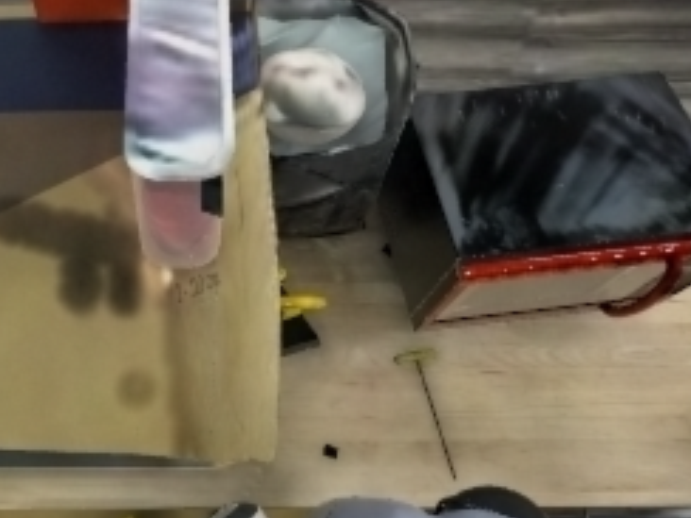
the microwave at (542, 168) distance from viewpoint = 121.2 cm
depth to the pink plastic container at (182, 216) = 79.6 cm
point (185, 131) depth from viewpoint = 72.5 cm
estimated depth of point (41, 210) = 93.6 cm
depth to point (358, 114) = 119.8 cm
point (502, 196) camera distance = 117.2 cm
